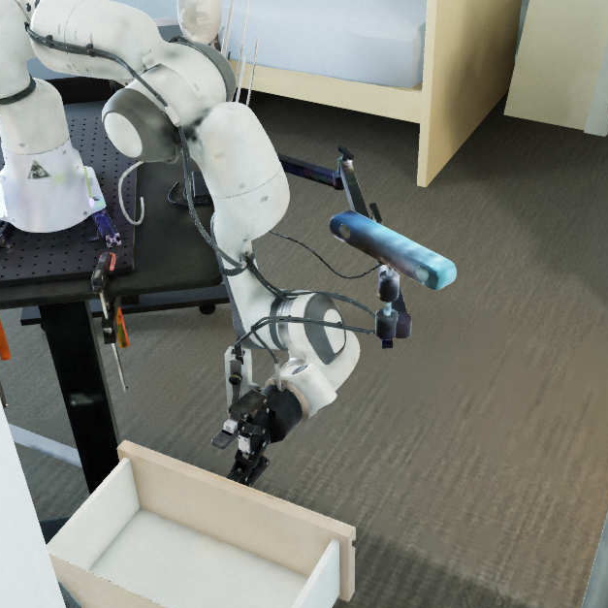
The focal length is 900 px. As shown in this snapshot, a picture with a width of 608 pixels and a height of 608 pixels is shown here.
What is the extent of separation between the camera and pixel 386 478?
214.9 centimetres

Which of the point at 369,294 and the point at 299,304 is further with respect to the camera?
the point at 369,294

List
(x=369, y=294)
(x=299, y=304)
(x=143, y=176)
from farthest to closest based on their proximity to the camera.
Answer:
1. (x=369, y=294)
2. (x=143, y=176)
3. (x=299, y=304)

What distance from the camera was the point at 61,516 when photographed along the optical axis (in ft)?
6.826

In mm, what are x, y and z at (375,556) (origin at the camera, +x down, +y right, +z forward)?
(554, 158, 1970)

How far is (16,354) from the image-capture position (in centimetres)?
255.4

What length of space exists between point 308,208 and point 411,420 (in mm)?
1091

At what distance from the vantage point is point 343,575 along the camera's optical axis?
4.077 feet

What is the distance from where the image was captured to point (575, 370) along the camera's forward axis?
2.440 metres

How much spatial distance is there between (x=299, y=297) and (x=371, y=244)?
31.9cm

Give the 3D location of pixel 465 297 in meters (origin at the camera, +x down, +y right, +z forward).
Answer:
(-0.021, 0.491, 2.718)

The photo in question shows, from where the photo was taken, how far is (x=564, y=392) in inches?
93.44

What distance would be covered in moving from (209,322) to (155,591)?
55.91 inches

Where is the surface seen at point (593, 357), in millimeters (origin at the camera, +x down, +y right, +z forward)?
(148, 802, 2483)

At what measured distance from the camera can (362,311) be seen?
267.3 cm

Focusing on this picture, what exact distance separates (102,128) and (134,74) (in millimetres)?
789

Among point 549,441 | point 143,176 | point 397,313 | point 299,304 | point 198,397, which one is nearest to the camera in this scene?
point 397,313

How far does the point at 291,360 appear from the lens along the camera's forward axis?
140.9 centimetres

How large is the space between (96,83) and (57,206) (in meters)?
0.615

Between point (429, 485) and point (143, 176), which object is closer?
point (143, 176)

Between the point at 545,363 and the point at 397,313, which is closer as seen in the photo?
the point at 397,313

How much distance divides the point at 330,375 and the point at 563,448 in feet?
3.390

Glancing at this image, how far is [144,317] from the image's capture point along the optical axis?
8.781ft
